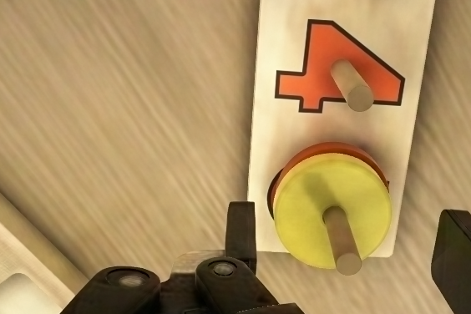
In its own camera frame, must the tool tip rise or drop to point straight at the surface at 232,135?
Up.
In its own camera frame, must the tool tip rise or drop to point straight at the surface at 424,141?
Up.
The surface at 438,178 within 1 inch of the fingers' ends? Yes or no?
No.
gripper to the surface at 424,141: go left or go right?
Right.
Is it a move to the right to line the TCP up with the surface at 232,135? Yes or no?
No.
What forward advance puts the fingertips level with the surface at 424,141? Report lengths in inches.
About 2 inches.
How far in front of the tool tip does the surface at 232,135 sit along the approach axis, ignoring sideways offset? Report lengths in inches.
About 2 inches.
